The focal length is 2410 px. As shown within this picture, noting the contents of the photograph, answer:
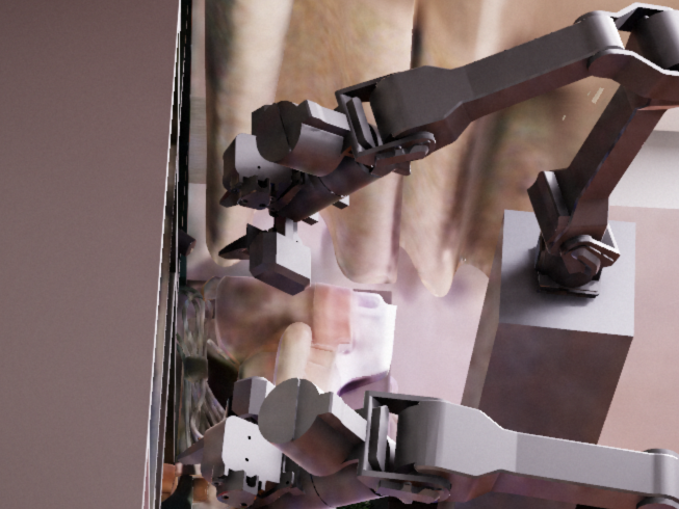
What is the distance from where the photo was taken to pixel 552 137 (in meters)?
2.76

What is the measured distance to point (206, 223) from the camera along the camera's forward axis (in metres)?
2.87

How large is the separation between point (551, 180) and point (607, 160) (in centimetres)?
9.1

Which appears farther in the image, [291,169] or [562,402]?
[562,402]

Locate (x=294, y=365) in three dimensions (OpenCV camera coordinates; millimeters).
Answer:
(-52, 129, 2816)

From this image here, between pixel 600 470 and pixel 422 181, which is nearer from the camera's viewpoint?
pixel 600 470

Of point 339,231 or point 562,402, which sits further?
point 339,231

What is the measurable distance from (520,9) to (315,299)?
52.1cm

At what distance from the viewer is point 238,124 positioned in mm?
2656

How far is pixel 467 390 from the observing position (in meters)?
2.83

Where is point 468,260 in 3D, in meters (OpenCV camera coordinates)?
(0.156, 0.007, 2.910)

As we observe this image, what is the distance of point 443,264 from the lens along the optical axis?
2.83m

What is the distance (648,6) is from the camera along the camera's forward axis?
7.256 ft

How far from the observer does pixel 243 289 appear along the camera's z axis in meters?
2.94

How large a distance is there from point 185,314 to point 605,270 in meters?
0.64

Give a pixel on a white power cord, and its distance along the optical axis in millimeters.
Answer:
[191,372], 2910 millimeters

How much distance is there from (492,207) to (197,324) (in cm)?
39.7

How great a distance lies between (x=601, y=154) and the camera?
7.589 ft
